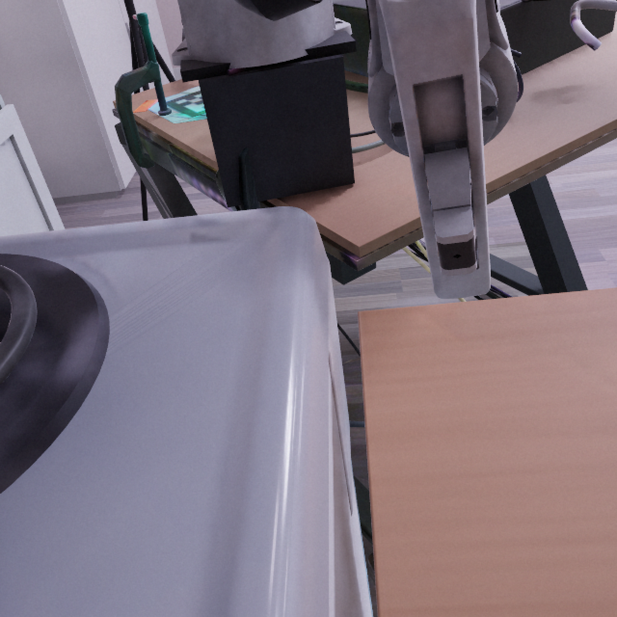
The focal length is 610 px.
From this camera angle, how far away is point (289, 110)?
23.97 inches

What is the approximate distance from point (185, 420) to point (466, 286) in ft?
0.810

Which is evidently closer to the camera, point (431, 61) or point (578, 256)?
point (431, 61)

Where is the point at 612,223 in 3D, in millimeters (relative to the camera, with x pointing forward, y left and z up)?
(1963, -973, 273)

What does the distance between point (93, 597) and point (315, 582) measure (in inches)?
2.04

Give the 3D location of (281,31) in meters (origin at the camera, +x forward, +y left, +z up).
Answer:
(0.573, 0.025, 0.259)

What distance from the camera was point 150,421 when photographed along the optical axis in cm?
18.6

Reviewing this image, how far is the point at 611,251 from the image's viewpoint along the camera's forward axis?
1.840 m

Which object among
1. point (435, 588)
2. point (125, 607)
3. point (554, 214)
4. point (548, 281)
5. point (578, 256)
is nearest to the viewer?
point (125, 607)

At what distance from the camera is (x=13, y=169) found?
1502 mm

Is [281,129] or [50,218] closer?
[281,129]

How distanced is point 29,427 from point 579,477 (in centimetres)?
16.7

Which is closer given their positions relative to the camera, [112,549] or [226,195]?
[112,549]

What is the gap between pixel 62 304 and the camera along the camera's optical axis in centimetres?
24.1

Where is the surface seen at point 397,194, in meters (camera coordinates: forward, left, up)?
(0.635, -0.092, 0.118)

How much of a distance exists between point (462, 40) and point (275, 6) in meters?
0.171

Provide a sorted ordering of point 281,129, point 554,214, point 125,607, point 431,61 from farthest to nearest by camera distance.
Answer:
1. point 554,214
2. point 281,129
3. point 431,61
4. point 125,607

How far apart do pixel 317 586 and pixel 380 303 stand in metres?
1.647

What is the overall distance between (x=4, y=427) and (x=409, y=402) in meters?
0.134

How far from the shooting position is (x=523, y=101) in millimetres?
788

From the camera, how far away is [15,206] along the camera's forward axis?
4.913ft

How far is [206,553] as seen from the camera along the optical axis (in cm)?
14.7

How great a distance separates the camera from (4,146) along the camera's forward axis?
57.86 inches
